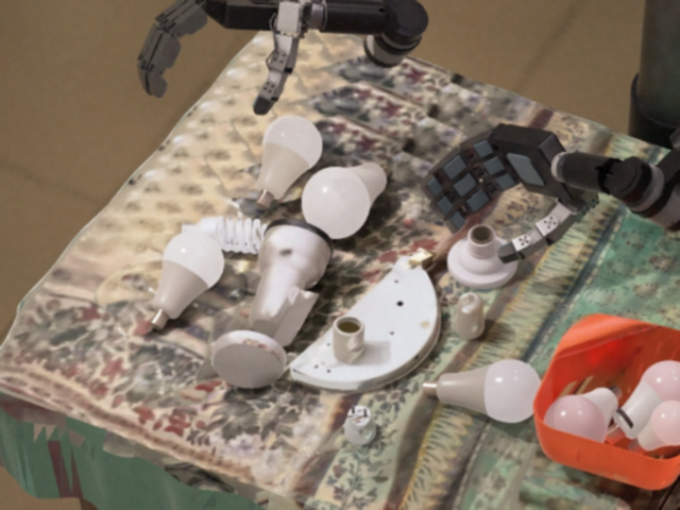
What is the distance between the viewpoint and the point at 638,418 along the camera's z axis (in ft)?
10.283

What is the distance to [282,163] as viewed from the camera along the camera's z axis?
3462mm

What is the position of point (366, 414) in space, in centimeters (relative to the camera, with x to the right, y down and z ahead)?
(3.5, 21.6, 317.4)

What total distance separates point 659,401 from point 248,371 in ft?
1.850

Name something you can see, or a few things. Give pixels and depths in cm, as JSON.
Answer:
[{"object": "white light bulb", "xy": [504, 389], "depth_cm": 315.4}, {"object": "large white bulb", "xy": [347, 208], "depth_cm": 336.9}, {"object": "white fixture plate", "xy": [357, 354], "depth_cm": 325.2}, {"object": "white spotlight fixture", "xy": [278, 308], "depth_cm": 327.5}]

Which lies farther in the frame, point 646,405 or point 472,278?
point 472,278

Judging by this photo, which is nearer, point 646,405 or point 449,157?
point 646,405

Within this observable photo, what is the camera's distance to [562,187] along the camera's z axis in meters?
3.273

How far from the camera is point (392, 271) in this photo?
11.030 ft

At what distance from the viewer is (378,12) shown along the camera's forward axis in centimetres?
334.3

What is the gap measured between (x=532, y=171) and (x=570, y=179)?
0.105 m

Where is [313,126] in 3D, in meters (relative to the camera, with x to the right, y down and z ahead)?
(-0.039, -0.190, 3.489)

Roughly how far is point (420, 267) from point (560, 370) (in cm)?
31.5

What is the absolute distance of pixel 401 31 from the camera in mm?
3362

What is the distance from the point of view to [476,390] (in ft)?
10.433

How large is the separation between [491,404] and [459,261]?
0.287 meters

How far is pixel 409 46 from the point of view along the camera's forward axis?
339.5 centimetres

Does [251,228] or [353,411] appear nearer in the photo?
[353,411]
